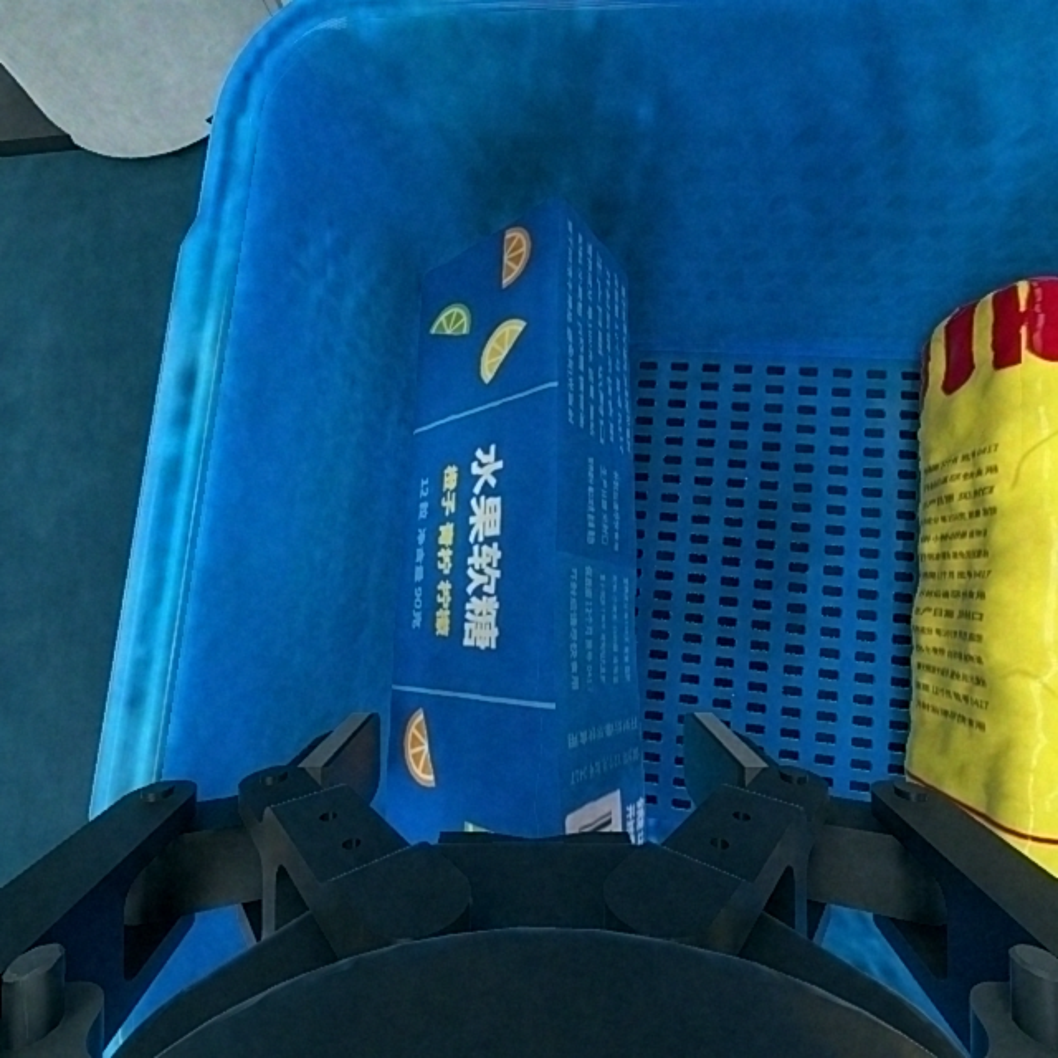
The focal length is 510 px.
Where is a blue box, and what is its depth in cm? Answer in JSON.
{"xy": [506, 518], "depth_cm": 13.5}
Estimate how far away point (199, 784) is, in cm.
11.5
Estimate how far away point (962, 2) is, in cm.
10.3
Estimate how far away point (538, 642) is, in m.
0.122
